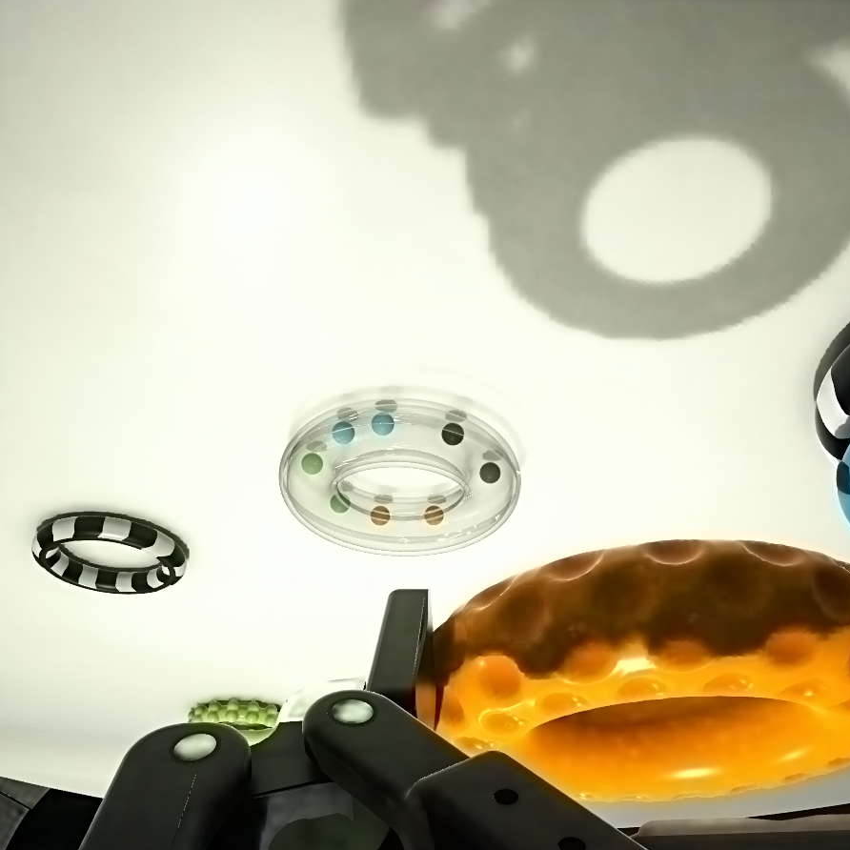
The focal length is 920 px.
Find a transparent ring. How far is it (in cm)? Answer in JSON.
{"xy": [310, 470], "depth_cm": 29.7}
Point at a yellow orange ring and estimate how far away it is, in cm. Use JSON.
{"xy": [602, 688], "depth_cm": 13.0}
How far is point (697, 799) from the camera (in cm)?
80.4
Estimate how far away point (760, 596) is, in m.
0.126
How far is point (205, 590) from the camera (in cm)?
42.6
